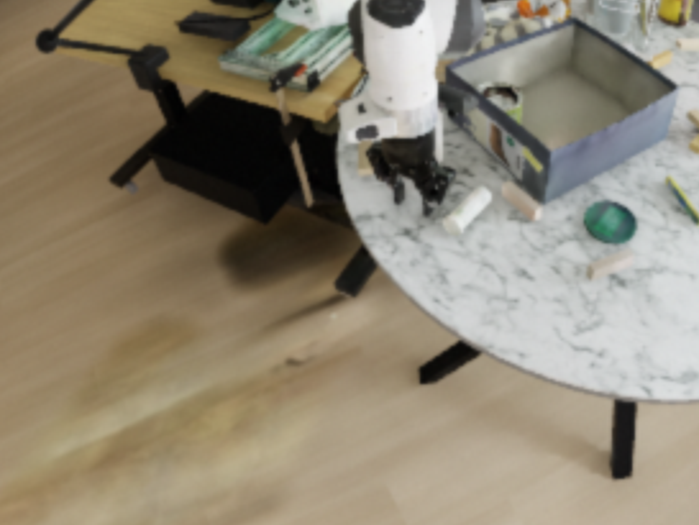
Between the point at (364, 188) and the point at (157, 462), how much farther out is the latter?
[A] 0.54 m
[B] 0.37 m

[A] 0.54 m

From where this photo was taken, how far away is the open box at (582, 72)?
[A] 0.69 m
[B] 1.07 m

[B] 1.07 m

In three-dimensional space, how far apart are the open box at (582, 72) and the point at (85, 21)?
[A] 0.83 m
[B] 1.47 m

[B] 1.47 m

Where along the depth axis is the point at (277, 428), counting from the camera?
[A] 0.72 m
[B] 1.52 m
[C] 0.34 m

[B] 1.52 m

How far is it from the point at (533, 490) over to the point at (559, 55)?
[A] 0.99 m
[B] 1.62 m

[A] 0.99 m

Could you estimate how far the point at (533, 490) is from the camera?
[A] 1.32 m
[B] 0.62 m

[A] 1.32 m

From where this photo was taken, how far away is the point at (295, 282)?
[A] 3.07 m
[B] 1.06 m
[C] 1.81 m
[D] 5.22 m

[C] 1.81 m

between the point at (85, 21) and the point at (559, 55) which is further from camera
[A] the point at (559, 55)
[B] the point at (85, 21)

[B] the point at (85, 21)

